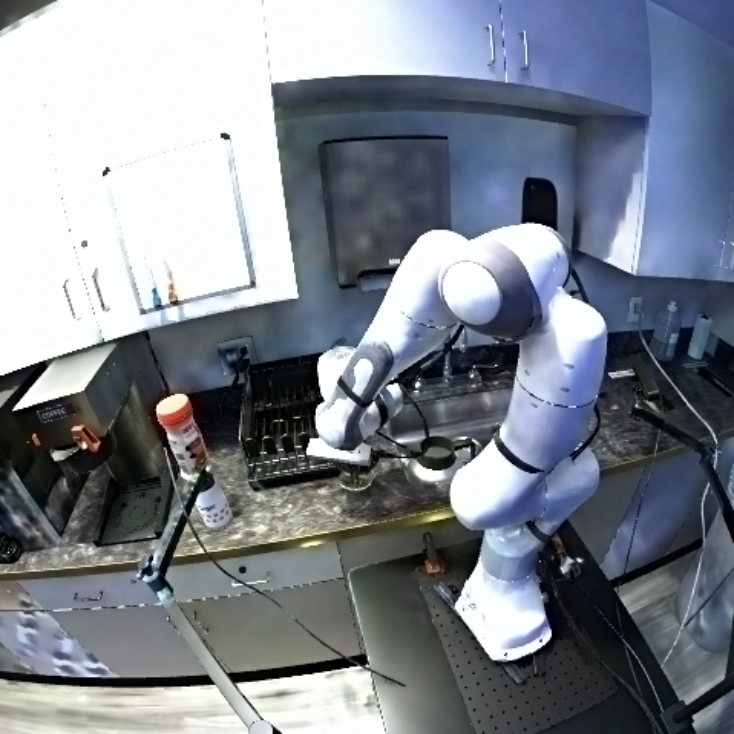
At what distance from the camera does the drawer @ [60, 589] appear?
A. 42.5 cm B. 84.6 cm
=> B
Looking at this photo, what's the depth of pixel [137, 302]?
A. 53.4 cm B. 85.6 cm
=> B
How far into the scene is pixel [725, 221], counting from the camera?
A. 51.3 cm B. 102.0 cm
=> B
I want to know how far pixel [475, 713] is from the camera.
A. 112.9 cm B. 79.1 cm C. 55.4 cm
=> C
